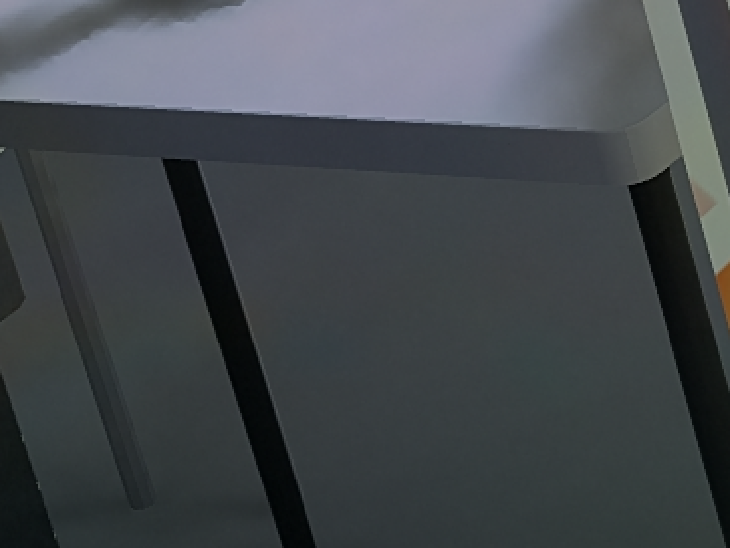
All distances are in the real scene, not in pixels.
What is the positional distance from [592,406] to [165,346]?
21.35 inches

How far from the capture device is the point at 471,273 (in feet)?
14.62

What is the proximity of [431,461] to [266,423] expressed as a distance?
1.007 feet

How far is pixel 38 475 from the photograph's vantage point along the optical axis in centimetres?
430.3

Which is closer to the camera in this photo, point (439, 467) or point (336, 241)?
point (439, 467)

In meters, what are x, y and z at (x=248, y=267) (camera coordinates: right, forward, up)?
(-0.114, 4.618, 0.007)

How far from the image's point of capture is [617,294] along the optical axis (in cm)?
432.0

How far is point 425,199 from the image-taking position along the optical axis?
4.65 m

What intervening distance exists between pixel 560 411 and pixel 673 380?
103mm

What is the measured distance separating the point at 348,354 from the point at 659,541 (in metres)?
0.59

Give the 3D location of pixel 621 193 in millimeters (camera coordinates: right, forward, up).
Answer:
(248, 4532, 78)

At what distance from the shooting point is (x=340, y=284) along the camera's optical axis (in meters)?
4.52

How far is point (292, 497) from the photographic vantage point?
3.86m

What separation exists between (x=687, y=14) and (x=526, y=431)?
1.74 meters

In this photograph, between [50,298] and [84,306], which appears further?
[50,298]

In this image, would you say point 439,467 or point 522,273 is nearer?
point 439,467

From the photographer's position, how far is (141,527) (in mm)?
4145

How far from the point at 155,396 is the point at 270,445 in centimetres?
56.5

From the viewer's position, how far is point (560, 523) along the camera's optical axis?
154.81 inches

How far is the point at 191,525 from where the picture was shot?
412.1cm

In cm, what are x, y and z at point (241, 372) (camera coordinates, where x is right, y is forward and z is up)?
(-10.1, 381.5, -8.0)
